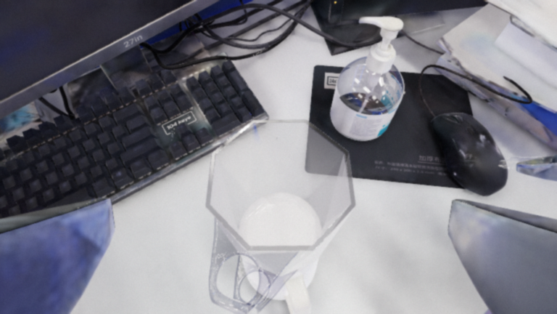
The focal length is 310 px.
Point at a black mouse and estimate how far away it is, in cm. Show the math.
Location: (462, 137)
Endpoints: (451, 113), (491, 194)
Size in the image = √((491 − 451)² + (194 − 113)²) = 90 px
Actual size ≈ 11.6 cm
Depth = focal length × actual size / size in the image = 310 × 11.6 / 90 = 40.0 cm
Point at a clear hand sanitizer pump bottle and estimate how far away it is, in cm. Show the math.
Location: (364, 109)
Endpoints: (335, 90), (396, 108)
Size in the image = √((396 − 335)² + (108 − 90)²) = 64 px
Actual size ≈ 8.1 cm
Depth = focal length × actual size / size in the image = 310 × 8.1 / 64 = 39.2 cm
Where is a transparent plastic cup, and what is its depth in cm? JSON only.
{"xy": [270, 203], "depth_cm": 26.4}
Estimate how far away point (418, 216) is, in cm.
39.0
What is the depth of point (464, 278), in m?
0.354
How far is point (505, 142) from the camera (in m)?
0.444
